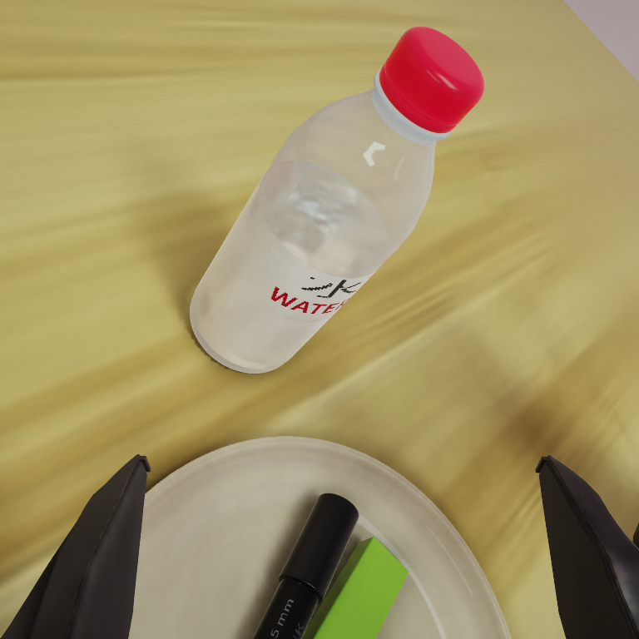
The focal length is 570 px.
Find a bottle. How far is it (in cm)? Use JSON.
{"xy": [299, 244], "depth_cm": 20.6}
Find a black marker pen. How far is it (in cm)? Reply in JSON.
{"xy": [299, 611], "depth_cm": 21.2}
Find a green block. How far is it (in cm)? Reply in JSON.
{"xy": [378, 586], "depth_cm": 24.0}
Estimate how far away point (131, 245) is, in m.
0.287
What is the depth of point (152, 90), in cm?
35.4
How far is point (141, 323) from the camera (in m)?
0.267
